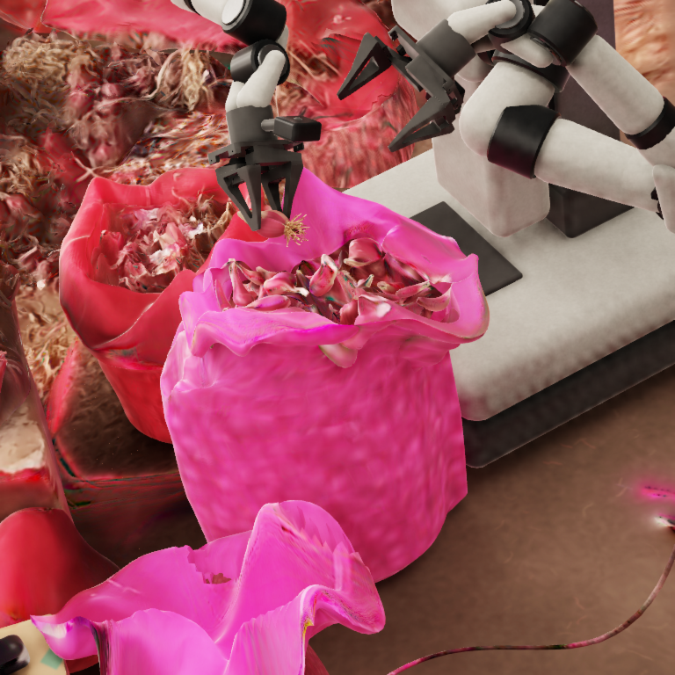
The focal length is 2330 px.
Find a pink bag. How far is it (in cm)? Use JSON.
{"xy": [239, 618], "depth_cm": 275.5}
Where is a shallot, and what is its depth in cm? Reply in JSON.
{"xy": [366, 249], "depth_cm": 289.6}
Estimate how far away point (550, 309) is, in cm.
311.6
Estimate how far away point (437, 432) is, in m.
2.975
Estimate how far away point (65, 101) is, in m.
3.755
